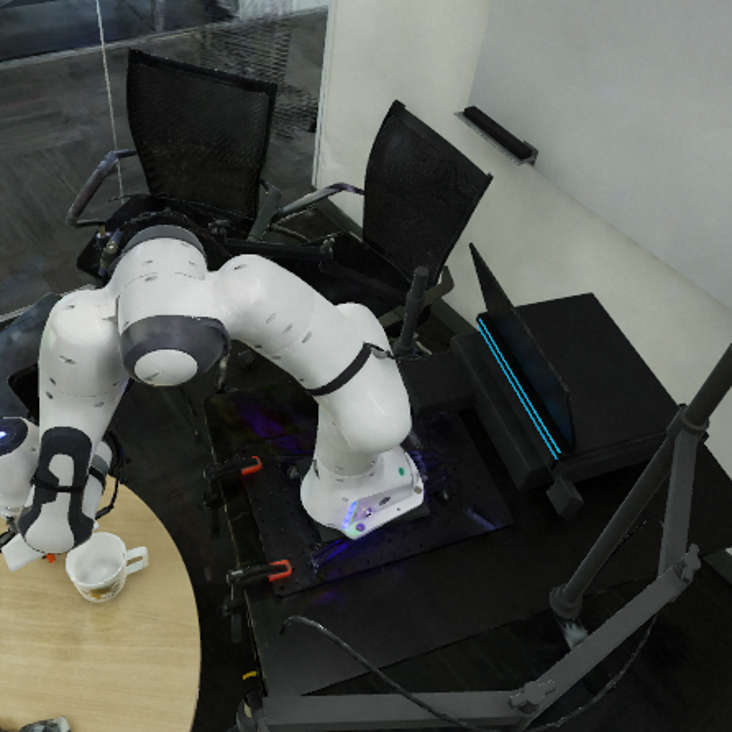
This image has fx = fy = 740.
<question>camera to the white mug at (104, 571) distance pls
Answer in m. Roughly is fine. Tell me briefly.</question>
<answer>Somewhere near 1.4 m.</answer>
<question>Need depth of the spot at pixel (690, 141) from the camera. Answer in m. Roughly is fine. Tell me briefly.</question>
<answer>The spot at pixel (690, 141) sits about 1.7 m away.</answer>
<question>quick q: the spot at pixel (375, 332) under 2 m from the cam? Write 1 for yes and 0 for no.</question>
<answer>1</answer>
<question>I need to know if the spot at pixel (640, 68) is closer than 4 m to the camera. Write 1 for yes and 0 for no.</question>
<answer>1</answer>
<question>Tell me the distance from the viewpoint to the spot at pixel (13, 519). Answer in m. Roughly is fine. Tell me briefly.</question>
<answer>Roughly 1.2 m.</answer>
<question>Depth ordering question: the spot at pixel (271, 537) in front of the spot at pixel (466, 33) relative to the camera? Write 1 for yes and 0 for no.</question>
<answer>1</answer>
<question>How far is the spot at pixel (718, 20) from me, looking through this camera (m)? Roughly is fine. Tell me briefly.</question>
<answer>About 1.5 m from the camera.</answer>
